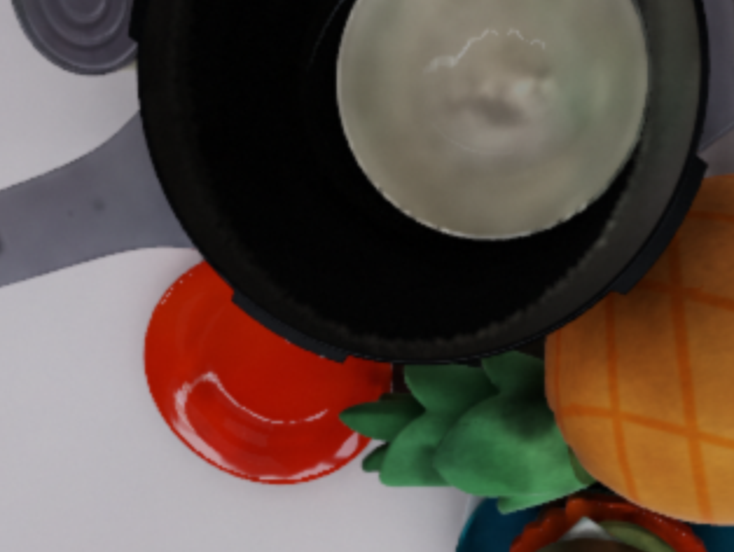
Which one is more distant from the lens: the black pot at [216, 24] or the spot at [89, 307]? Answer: the spot at [89, 307]
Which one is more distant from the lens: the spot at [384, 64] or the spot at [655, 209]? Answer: the spot at [384, 64]
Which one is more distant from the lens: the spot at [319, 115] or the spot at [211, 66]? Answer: the spot at [319, 115]
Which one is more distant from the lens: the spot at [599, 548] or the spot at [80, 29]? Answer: the spot at [599, 548]
